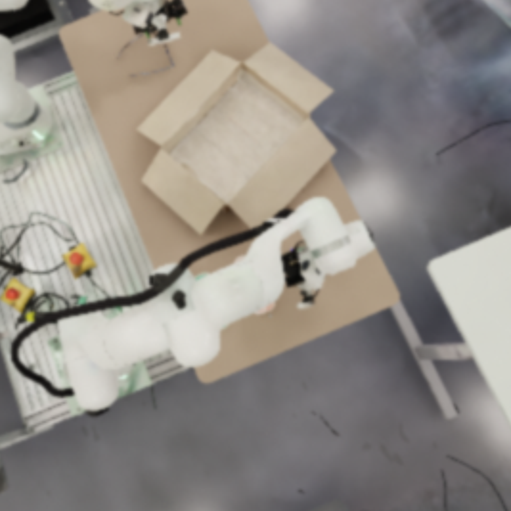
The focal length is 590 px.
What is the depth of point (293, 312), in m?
1.618
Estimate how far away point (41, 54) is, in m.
2.900
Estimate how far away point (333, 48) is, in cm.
275.2
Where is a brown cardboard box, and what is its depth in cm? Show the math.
Location: (177, 108)
Edge pixels: (172, 209), (303, 67)
Size in the image = sqrt((303 - 172)^2 + (209 - 67)^2) = 193 px
Actual size: about 56.9 cm
Depth = focal length * actual size / size in the image = 590 * 56.9 / 193 = 173.9 cm
